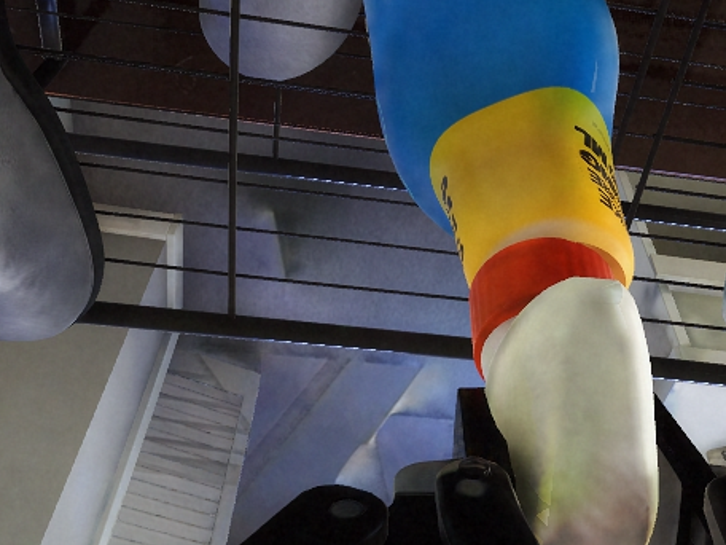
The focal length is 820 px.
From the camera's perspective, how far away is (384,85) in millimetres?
241

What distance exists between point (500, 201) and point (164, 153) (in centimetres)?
46.7

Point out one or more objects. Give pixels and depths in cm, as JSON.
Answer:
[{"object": "black shoe rack", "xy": [344, 335], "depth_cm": 48.7}, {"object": "blue spray bottle", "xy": [487, 171], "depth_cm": 19.8}]

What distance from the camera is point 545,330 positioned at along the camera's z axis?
5.29 inches

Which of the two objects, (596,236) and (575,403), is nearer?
(575,403)

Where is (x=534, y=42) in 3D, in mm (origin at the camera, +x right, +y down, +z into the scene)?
(45, -60, 211)

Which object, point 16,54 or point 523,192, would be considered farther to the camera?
point 16,54

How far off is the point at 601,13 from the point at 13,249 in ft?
0.901

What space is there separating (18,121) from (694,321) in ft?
3.420

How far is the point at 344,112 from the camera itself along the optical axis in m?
0.747

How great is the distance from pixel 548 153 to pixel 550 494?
0.304ft

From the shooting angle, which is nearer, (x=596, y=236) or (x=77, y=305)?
(x=596, y=236)

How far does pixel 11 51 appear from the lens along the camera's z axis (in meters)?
0.383

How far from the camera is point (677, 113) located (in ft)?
2.385

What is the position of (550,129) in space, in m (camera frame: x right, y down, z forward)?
(0.046, -0.035, 0.201)

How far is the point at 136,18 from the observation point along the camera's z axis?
0.705m

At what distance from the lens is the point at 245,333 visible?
485mm

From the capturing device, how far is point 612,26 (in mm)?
222
